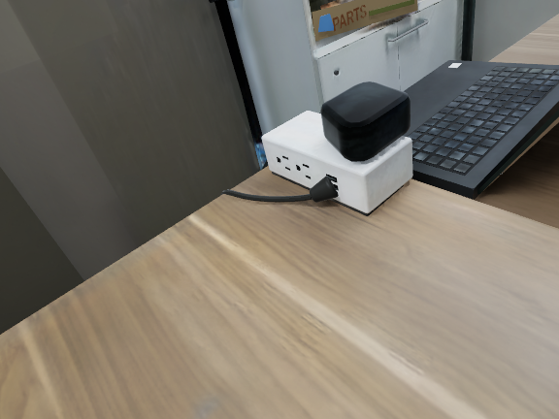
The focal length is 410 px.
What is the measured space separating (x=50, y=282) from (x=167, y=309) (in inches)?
54.10

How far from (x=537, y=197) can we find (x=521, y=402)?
0.805 feet

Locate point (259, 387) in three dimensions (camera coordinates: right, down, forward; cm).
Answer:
(-1.2, 11.3, 26.1)

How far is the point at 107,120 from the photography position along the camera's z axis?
56.32 inches

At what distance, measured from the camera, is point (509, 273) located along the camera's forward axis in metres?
0.285

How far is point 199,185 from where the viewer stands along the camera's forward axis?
176.8 centimetres

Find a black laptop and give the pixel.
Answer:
(464,142)

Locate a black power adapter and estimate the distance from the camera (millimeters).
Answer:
(345, 115), 347 millimeters

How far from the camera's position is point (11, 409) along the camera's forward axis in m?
0.290

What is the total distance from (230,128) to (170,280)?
4.846ft

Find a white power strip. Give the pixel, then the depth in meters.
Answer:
(385, 175), 0.360 meters

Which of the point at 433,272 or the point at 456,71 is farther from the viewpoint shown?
the point at 456,71

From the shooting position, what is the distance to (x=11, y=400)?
0.297m

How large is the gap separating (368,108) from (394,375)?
0.216 metres

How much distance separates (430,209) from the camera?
14.03 inches

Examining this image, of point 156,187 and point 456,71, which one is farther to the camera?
point 156,187

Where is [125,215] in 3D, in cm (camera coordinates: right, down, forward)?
(-58.3, 2.4, 159.4)

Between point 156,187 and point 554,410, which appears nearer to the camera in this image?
point 554,410

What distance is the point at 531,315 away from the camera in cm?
25.6

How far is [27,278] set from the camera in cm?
143.5
